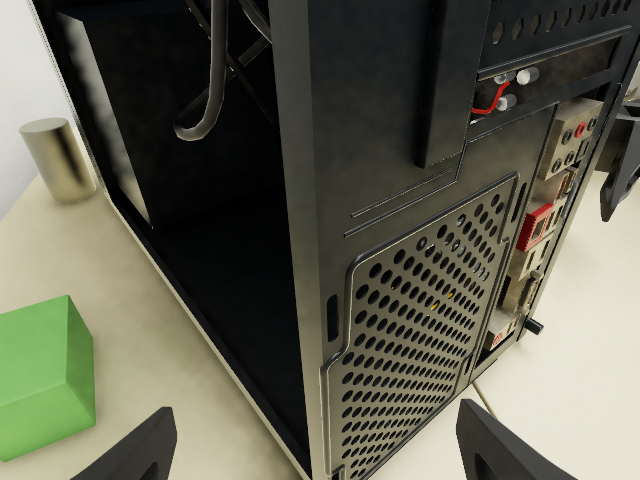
How far does the tin at [52, 154] lie from the point of view of this shot? (Unit: cm) A rough figure will do. Answer: 44 cm.
How far does the surface at [451, 202] lie from the point of view of this shot? (Unit: cm) A rough figure will do. Answer: 13 cm.
How far does the surface at [438, 265] lie from the point of view of this shot? (Unit: cm) A rough figure will do. Answer: 15 cm.
How far does the surface at [593, 471] lie from the point of view of this shot? (Unit: cm) A rough figure will do. Answer: 22 cm.
